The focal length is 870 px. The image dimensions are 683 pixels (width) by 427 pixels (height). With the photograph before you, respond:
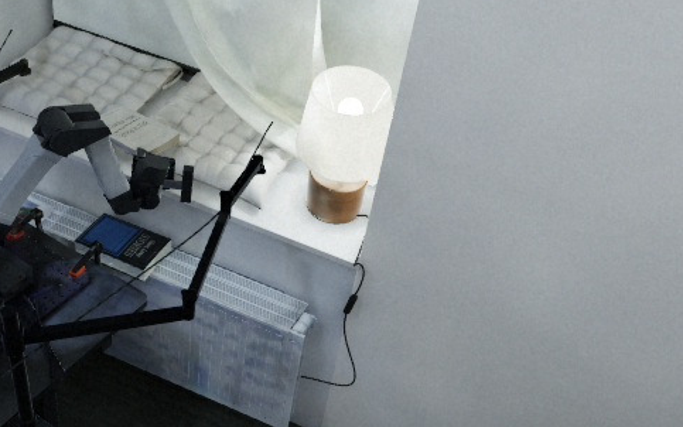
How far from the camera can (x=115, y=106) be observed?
2387 millimetres

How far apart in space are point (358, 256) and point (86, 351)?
69.1cm

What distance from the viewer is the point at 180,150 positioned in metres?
2.286

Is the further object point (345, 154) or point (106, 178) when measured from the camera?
point (345, 154)

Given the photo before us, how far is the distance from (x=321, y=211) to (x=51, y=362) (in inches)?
30.60

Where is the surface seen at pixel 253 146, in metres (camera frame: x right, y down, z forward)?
(-0.237, -0.181, 2.343)

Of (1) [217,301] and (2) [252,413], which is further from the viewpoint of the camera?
(2) [252,413]

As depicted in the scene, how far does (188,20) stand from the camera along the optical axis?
2.178 m

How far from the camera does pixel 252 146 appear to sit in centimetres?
234.3

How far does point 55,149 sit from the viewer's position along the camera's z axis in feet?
5.656

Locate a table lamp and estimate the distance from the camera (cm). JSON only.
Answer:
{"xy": [354, 108], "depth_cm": 208.7}

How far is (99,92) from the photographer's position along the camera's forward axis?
2.430 m

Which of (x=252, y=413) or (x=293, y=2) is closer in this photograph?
(x=293, y=2)

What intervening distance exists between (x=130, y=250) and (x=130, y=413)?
1.963 feet

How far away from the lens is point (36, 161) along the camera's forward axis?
68.49 inches

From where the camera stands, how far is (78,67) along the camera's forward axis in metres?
2.503

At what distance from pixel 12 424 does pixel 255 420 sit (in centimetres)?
107.7

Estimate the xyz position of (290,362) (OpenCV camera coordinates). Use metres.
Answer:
(-0.135, 0.393, 2.298)
